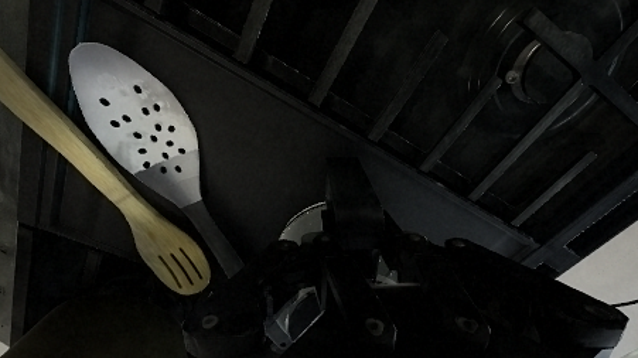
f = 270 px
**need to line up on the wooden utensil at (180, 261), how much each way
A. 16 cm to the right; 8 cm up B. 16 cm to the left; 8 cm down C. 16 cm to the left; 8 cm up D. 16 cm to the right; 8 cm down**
B

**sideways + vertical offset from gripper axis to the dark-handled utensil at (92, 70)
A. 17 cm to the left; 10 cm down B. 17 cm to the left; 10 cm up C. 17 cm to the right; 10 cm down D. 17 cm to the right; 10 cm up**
B

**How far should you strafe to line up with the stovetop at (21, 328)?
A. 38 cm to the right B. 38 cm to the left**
B

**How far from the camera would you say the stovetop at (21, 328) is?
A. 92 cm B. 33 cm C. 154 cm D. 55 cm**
B

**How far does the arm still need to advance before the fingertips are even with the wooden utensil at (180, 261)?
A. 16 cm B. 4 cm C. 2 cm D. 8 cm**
D

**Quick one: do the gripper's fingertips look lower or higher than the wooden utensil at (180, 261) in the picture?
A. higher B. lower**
A

